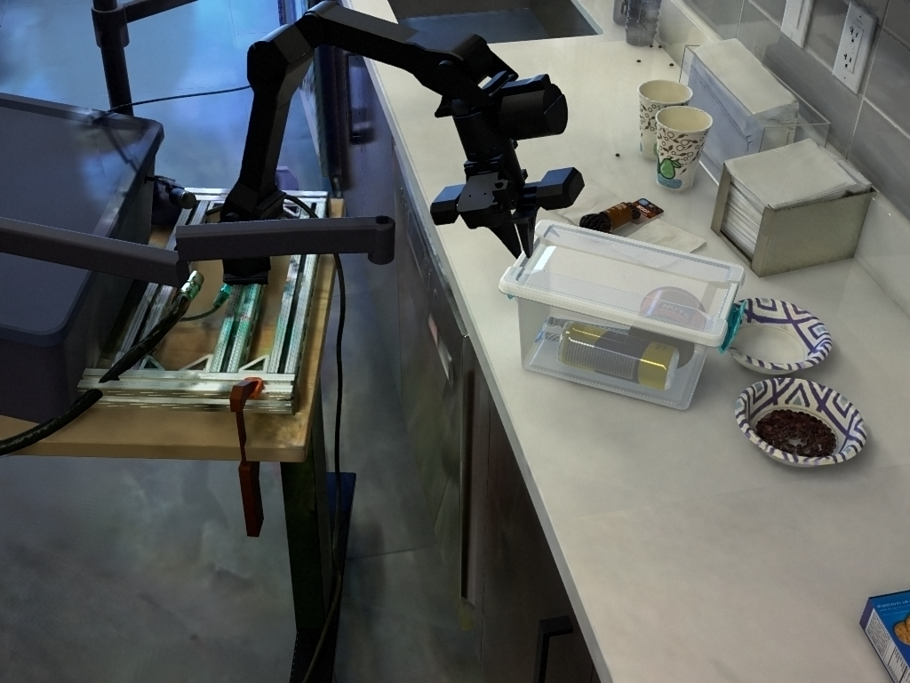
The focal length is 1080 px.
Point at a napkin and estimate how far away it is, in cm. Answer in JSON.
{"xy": [804, 159], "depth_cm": 156.2}
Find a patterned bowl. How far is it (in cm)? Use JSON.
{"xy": [854, 430], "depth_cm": 125.6}
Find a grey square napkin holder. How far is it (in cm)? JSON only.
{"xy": [788, 248], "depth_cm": 153.2}
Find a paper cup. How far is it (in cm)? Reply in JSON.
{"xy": [690, 128], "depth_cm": 173.1}
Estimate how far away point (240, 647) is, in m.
2.067
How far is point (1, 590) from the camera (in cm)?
216.6
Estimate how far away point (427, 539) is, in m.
2.283
